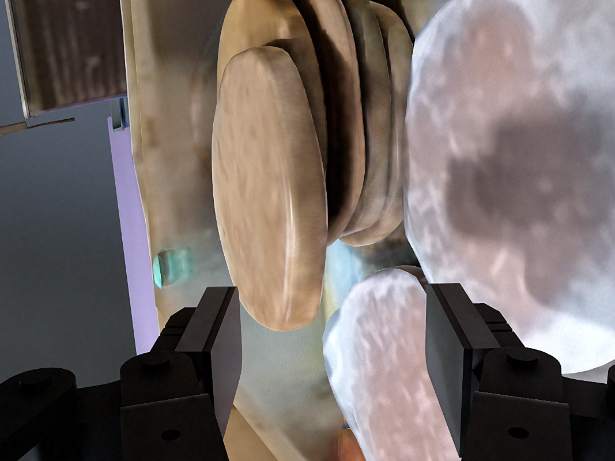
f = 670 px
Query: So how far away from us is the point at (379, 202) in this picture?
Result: 242 millimetres, roughly.
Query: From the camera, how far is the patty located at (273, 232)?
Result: About 216 millimetres from the camera.
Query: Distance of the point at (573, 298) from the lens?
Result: 165 millimetres.
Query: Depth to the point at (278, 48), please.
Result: Looks like 217 millimetres.
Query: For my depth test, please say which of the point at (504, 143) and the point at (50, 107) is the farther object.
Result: The point at (50, 107) is more distant.
